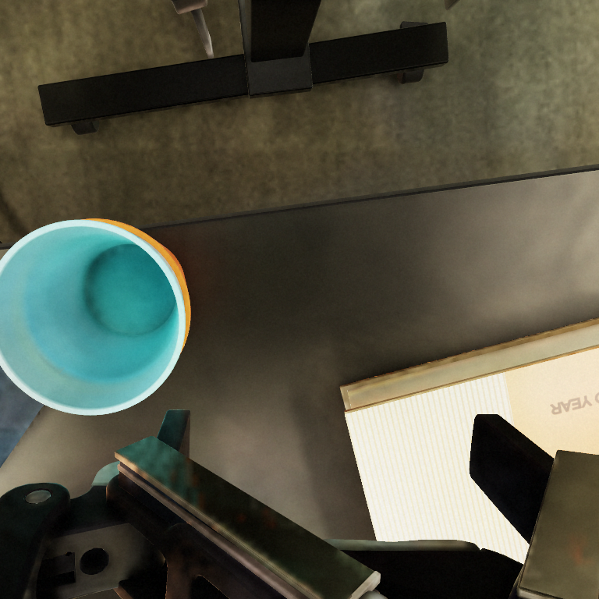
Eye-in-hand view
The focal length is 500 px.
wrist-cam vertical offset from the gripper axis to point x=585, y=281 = Up by 1.1 inches
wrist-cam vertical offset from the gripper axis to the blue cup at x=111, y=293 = Up by 1.0 inches
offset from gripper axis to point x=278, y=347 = Left by 0.2 inches, down by 0.5 inches
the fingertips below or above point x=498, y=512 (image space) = Above
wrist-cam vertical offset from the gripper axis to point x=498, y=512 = Down by 3.8 inches
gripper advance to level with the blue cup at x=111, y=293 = 4.5 inches
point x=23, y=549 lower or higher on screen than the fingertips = Lower
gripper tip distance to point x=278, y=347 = 5.4 inches
